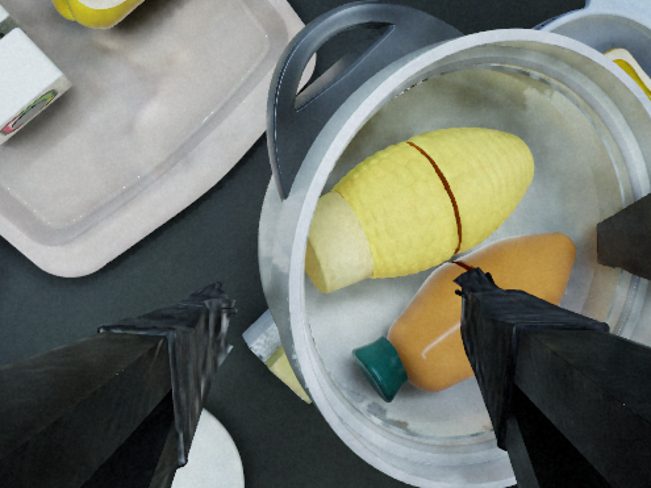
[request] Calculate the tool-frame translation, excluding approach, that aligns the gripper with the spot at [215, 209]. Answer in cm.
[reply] 6.1 to the left / 5.9 down
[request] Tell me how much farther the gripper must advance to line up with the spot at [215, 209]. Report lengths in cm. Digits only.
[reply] 15.0
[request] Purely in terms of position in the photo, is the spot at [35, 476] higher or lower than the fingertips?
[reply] lower
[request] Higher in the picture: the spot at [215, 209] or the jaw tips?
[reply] the spot at [215, 209]
